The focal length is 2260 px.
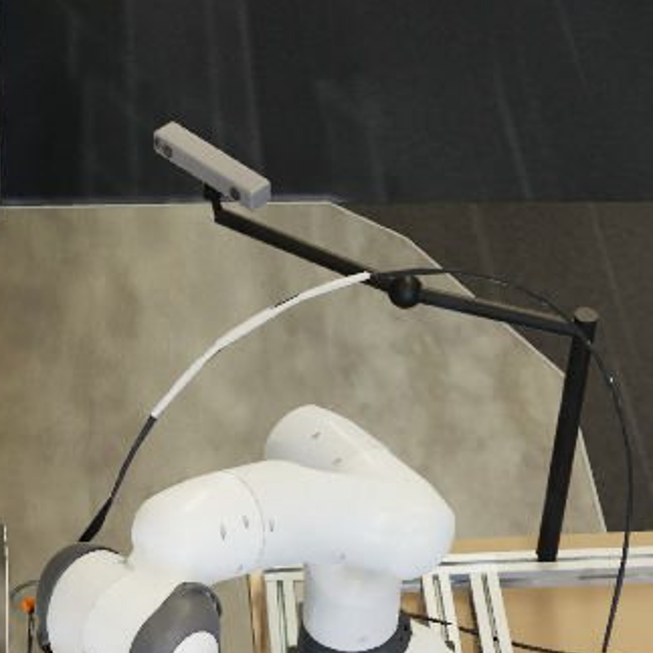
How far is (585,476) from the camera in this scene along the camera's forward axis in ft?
13.705

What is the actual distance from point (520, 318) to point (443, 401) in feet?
5.440

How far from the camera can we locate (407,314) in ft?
14.868

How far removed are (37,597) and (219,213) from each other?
2.201 feet

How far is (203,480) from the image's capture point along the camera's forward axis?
2.301 metres

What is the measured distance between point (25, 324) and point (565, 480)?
1.877 meters

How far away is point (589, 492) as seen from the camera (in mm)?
4143

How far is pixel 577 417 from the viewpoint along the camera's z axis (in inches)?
107.84

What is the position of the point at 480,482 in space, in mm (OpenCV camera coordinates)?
(283, 287, 4150)

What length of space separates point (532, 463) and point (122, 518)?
77.1 cm

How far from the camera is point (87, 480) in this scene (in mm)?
4102

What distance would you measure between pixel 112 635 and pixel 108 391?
6.903ft

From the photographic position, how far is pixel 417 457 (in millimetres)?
4194

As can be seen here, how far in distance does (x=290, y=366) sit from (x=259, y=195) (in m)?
1.690

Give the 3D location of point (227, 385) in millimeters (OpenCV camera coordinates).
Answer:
(-190, 112, 4331)

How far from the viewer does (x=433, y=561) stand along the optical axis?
239.8cm

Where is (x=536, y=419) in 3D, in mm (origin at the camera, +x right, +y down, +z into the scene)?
(401, 178, 4297)

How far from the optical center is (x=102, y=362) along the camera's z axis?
436.4cm
